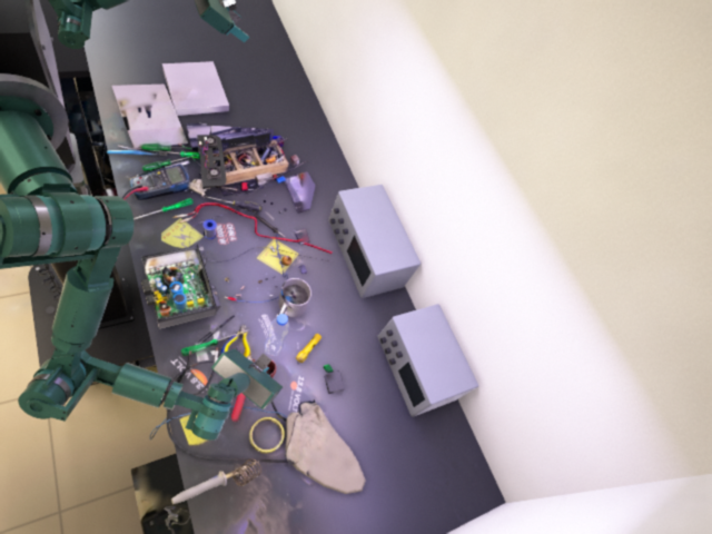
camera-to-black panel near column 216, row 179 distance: 5.1 ft.
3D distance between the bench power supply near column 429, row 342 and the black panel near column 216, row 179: 2.8 ft.
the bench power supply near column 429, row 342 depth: 4.5 ft.
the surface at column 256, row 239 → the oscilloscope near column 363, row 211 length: 1.2 ft.
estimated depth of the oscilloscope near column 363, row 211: 5.0 ft.
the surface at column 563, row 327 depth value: 3.4 ft.
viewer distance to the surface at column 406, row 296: 5.2 ft.
